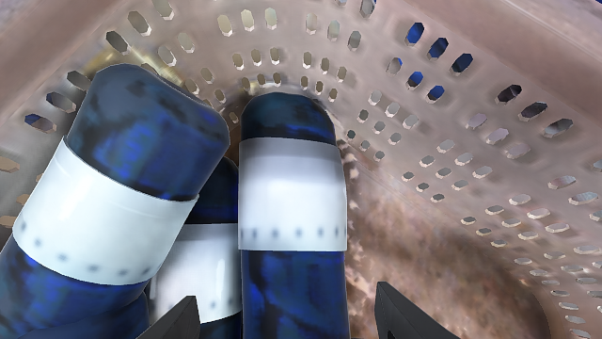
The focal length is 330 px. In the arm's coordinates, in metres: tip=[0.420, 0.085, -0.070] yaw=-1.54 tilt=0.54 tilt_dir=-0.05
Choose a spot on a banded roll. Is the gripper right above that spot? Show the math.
Banded roll: at (293, 214)
Where the gripper would land: (286, 291)
Error right in the image ≈ 0.004 m
Error up in the image ≈ 0.029 m
Image right, in the arm's axes = (cos(yaw), sin(yaw)) = (cos(-1.54), sin(-1.54)) = (0.031, -1.000)
Image up, in the arm's axes = (-sin(yaw), cos(yaw)) = (1.000, 0.031)
Move = error right * image right + error up * image up = 0.004 * (0.031, -1.000) + 0.029 * (1.000, 0.031) = (0.029, -0.003) m
Target = tip + move = (0.420, 0.085) + (0.029, -0.003) = (0.449, 0.082) m
Distance to move = sqrt(0.029^2 + (-0.003)^2) = 0.029 m
Lined up (within 0.02 m)? 0.029 >= 0.02, so no
